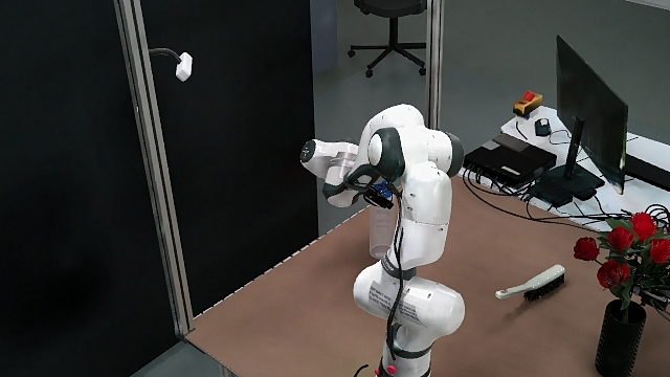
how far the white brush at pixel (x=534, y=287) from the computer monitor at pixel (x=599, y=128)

approximately 2.1 feet

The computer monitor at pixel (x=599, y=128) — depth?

approximately 8.3 feet

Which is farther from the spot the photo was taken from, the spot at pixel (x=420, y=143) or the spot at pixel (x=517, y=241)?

the spot at pixel (x=517, y=241)

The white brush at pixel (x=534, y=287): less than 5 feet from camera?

no

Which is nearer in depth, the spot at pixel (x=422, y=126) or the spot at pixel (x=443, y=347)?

the spot at pixel (x=422, y=126)

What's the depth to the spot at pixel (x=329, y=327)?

approximately 7.1 feet

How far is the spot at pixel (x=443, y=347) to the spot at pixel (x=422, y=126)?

approximately 2.2 feet

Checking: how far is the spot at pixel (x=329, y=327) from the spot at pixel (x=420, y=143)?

approximately 2.4 feet

